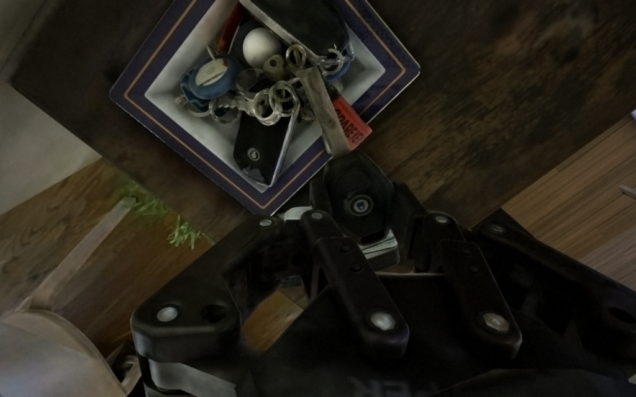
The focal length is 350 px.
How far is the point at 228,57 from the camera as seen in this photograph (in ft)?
0.766

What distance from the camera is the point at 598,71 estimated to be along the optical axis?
10.34 inches

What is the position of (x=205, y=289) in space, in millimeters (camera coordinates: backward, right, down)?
(-85, -28, 23)

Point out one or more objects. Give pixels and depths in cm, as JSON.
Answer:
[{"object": "black car key", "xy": [353, 208], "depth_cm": 16.2}, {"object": "dark red curved strip", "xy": [231, 29], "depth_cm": 22.4}]

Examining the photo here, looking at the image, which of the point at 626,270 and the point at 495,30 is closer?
the point at 495,30

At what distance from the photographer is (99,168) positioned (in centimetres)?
107.2

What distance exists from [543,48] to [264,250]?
264mm

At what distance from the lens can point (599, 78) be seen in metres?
0.265

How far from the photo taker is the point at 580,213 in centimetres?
118.3

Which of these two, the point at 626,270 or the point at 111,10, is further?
the point at 626,270

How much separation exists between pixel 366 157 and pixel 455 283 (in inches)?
3.19

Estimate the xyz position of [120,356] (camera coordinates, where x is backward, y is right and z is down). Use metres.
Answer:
(-1.296, -0.741, 0.596)

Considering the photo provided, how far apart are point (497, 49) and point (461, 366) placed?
10.03 inches

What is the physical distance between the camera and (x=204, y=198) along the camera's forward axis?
0.299m

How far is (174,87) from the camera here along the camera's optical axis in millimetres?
254

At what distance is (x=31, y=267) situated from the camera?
4.003ft

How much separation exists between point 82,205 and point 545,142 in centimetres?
127.2

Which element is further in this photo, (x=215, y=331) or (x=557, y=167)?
(x=557, y=167)
